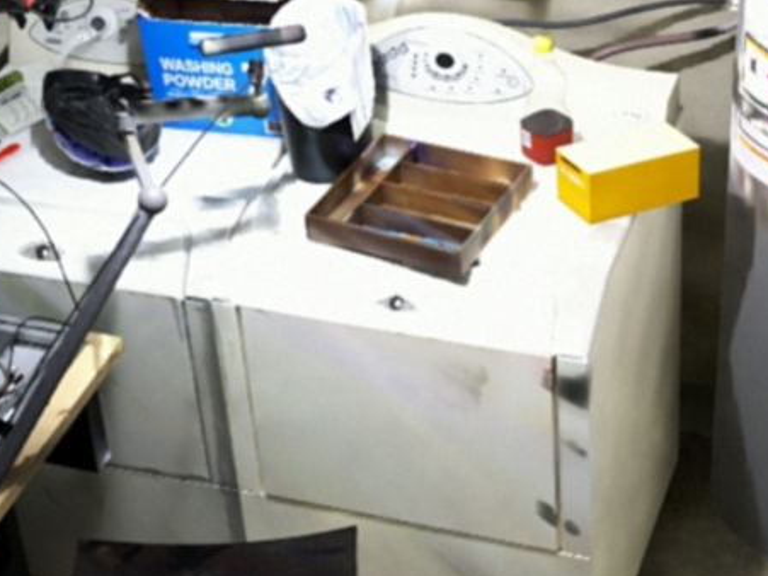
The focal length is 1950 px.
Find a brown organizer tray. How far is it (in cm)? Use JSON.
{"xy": [394, 179], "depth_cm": 350.6}
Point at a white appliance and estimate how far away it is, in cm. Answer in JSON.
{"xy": [353, 401], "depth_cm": 344.5}
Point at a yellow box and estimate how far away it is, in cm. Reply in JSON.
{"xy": [659, 174], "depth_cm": 338.2}
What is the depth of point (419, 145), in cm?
356.5
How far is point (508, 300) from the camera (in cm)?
328.9
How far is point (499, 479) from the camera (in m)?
3.426
